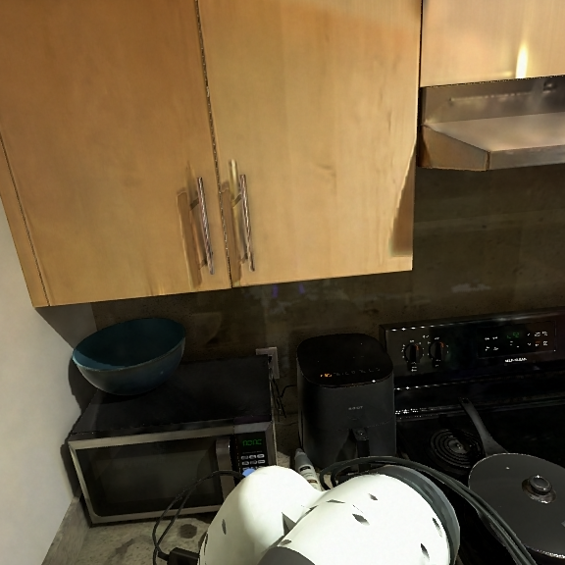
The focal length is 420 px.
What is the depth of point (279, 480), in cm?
40.9
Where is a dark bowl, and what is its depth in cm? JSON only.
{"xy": [121, 350], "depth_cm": 124.2}
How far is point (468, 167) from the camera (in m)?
0.768
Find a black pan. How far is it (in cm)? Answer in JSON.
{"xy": [489, 443], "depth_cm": 104.4}
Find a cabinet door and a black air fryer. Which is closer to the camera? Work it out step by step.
Cabinet door: pixel (299, 134), depth ≈ 83.6 cm
Black air fryer: pixel (358, 361), depth ≈ 114.8 cm
Depths: 83.6 < 114.8
Closer to the camera: cabinet door
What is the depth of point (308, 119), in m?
0.827
